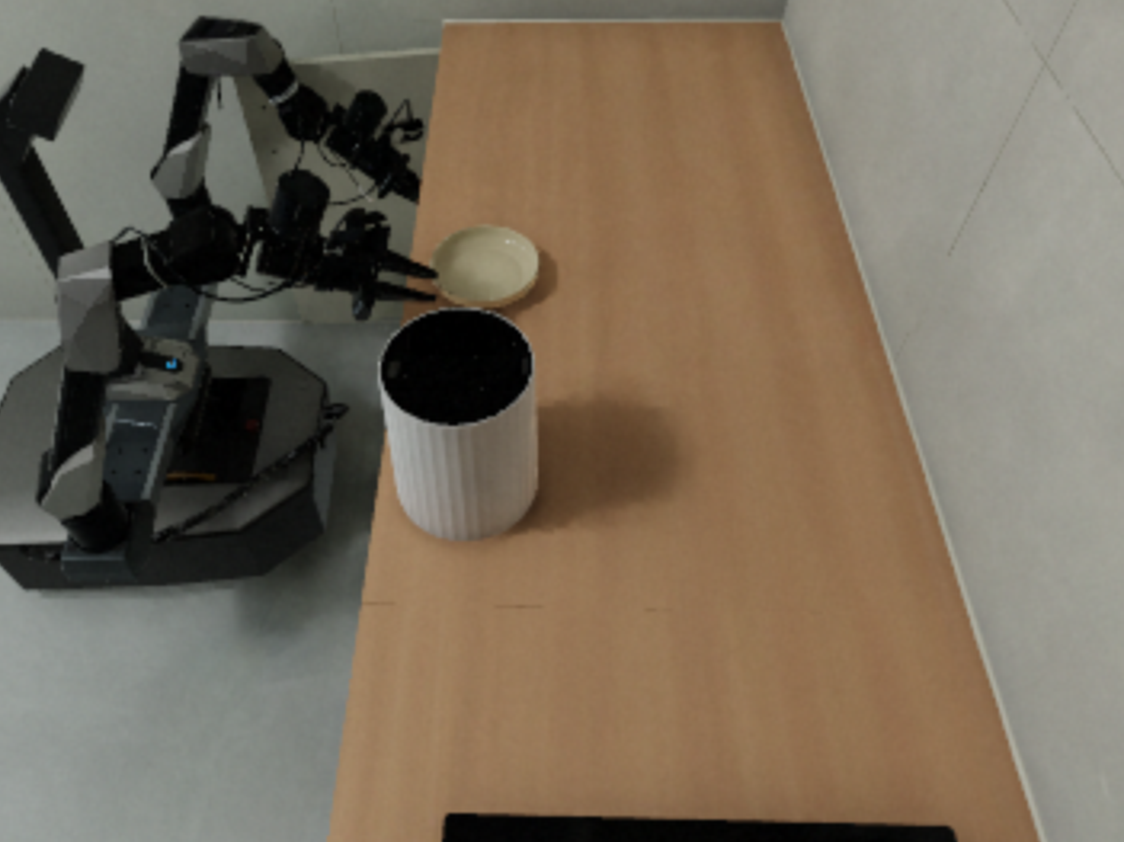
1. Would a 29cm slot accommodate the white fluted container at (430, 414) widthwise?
Yes.
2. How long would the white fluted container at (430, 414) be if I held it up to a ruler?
Approximately 23.9cm.
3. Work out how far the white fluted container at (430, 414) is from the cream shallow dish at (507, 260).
Approximately 44.0cm.
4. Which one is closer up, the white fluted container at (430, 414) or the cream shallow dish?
The white fluted container.
